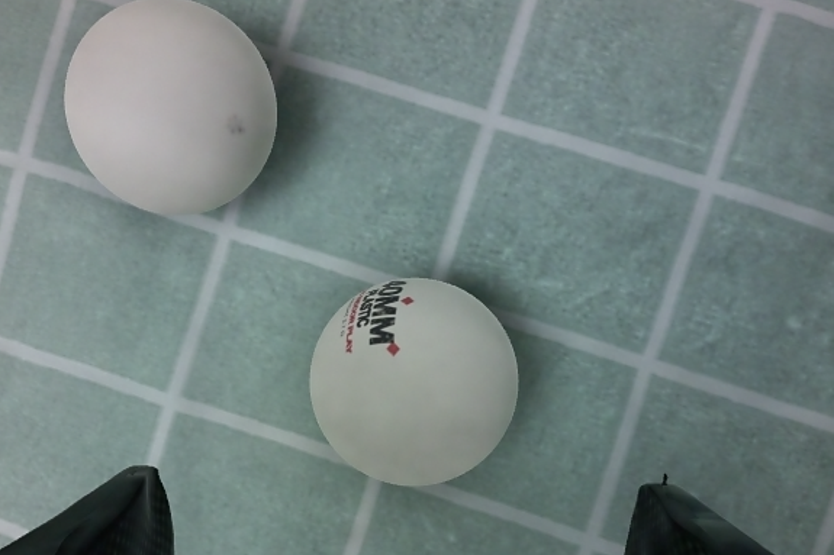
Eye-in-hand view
### pixel <251, 442> or the white table tennis ball at <401, 389> closer to fingers
A) pixel <251, 442>
B) the white table tennis ball at <401, 389>
B) the white table tennis ball at <401, 389>

### How should I move, left or right, to get my gripper in line with pixel <776, 89>?
A) left
B) right
B) right

### Left or right of the gripper: pixel <725, 255>?
A) left
B) right
B) right

### I need the approach-axis distance from the fingertips to pixel <776, 89>.
A) 8.8 cm
B) 42.1 cm
C) 19.2 cm
A) 8.8 cm

### would 20 cm of forward travel leave the gripper short of pixel <725, 255>
A) No
B) Yes
A) No

